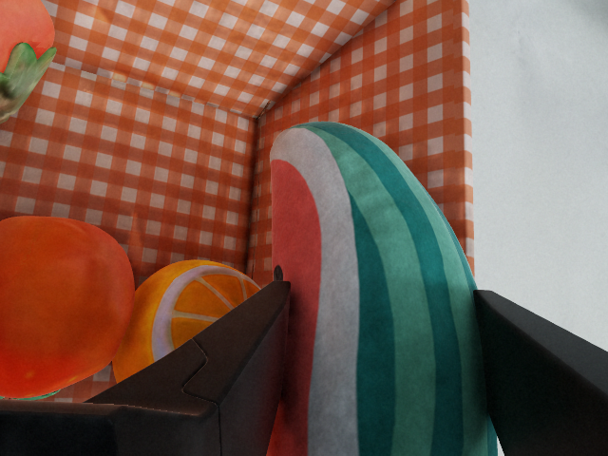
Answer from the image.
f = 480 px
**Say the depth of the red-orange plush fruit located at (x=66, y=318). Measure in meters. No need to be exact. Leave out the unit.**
0.12

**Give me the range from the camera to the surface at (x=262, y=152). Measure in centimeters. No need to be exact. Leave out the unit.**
21

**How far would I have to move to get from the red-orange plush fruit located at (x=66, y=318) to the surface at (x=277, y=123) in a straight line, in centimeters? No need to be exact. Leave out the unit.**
12

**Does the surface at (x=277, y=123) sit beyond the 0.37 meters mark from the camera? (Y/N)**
N.

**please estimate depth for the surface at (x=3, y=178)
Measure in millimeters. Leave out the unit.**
161

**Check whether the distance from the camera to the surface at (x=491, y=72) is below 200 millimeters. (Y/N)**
N.

